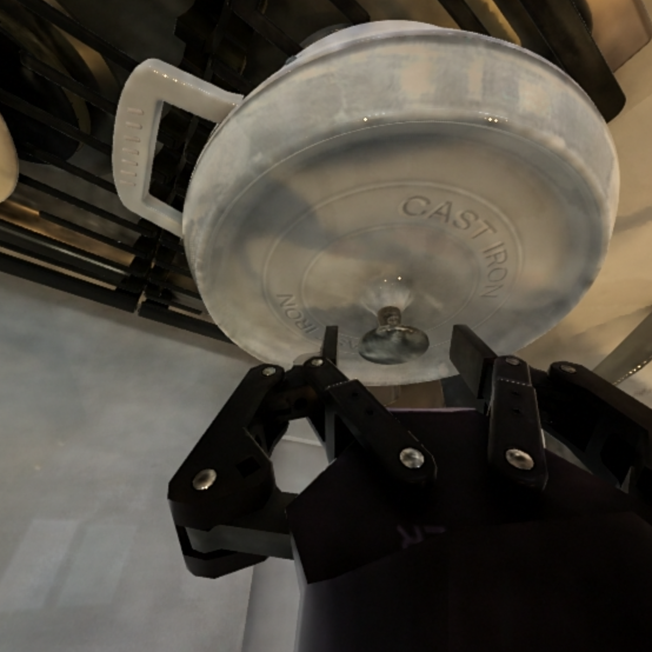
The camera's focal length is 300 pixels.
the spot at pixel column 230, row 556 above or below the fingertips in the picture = Below.
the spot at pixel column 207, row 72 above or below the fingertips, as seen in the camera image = Above.
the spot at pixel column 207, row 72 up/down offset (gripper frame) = Up 16.8 centimeters.
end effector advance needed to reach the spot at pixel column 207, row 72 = 14.9 centimeters.
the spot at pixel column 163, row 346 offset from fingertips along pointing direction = 24.7 centimeters.
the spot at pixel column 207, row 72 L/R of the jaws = Left.
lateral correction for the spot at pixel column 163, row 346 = Left.
